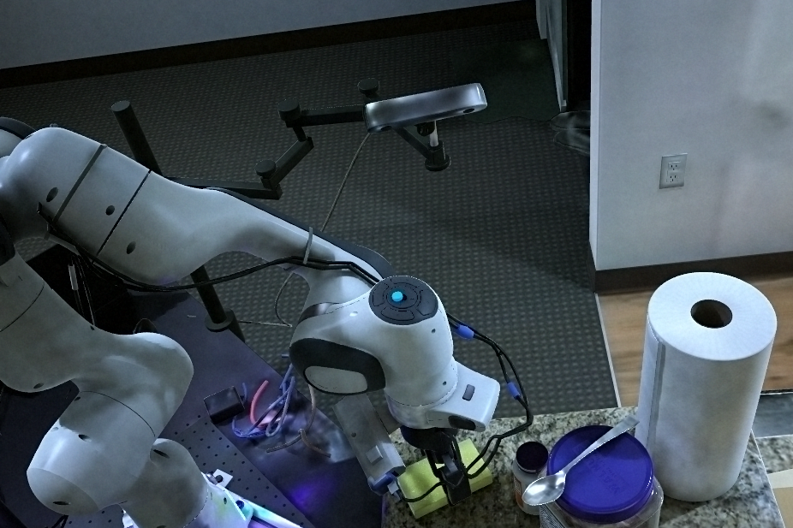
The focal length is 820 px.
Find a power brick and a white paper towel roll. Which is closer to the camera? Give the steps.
Power brick: pixel (229, 405), depth ≈ 150.6 cm
White paper towel roll: pixel (706, 384), depth ≈ 87.1 cm
Compare the depths: 87.1 < 150.6
Closer to the camera: white paper towel roll
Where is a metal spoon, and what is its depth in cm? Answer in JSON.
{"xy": [552, 486], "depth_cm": 88.4}
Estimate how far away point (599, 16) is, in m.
1.985
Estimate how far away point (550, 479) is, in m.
0.888
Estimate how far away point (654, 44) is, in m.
2.025
